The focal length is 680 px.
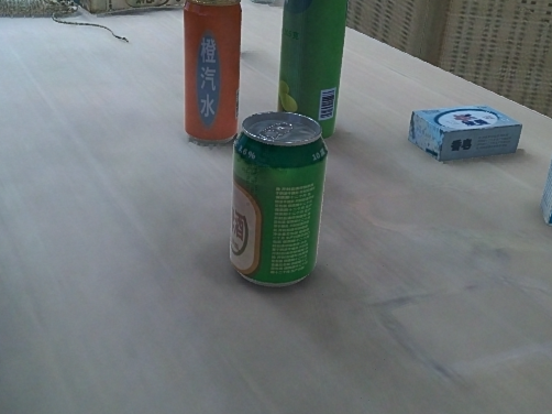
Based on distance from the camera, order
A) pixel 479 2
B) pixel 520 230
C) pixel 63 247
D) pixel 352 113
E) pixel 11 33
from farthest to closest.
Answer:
pixel 479 2 → pixel 11 33 → pixel 352 113 → pixel 520 230 → pixel 63 247

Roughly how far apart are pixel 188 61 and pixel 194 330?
322 millimetres

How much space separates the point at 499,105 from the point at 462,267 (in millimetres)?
413

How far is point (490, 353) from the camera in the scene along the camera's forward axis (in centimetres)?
44.5

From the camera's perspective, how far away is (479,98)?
2.940 ft

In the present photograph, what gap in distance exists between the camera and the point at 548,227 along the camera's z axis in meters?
0.600

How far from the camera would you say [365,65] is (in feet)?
3.258

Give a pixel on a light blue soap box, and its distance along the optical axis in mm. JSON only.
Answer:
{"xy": [492, 135], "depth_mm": 716}

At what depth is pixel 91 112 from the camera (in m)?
0.769

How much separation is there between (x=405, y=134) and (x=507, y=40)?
1065 millimetres

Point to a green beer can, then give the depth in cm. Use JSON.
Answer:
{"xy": [279, 222], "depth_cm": 46.5}

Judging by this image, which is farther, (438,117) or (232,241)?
(438,117)

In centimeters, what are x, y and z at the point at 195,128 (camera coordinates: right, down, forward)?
(-8.3, -8.1, 70.4)

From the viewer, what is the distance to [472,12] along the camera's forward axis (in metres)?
1.684

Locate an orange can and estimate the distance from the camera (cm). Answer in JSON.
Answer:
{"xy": [214, 55], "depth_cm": 66.3}

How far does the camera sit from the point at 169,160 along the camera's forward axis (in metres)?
0.674

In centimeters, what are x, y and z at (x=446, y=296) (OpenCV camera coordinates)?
(12.7, 6.6, 49.8)

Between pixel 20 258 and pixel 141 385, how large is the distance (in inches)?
6.66

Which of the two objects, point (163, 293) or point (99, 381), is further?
point (163, 293)

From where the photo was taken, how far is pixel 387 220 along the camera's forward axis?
593mm
